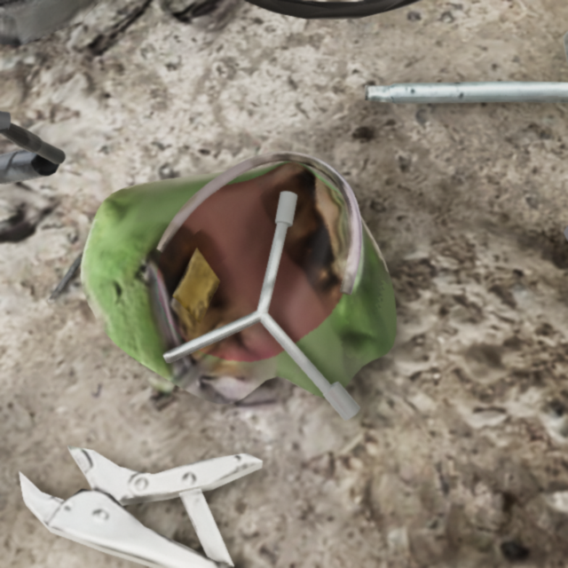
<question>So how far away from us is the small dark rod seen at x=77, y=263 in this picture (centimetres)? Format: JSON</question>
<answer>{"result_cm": 71.2}</answer>
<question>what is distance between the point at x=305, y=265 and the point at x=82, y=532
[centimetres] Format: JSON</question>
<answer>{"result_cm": 20.7}</answer>
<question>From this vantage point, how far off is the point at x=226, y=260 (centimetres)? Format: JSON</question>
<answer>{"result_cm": 68.2}</answer>
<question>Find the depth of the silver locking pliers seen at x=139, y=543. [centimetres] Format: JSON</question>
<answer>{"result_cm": 61.6}</answer>
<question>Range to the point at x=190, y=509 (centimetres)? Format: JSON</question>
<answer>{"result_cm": 63.3}</answer>
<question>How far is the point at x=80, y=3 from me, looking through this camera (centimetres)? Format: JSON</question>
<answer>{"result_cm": 53.2}</answer>
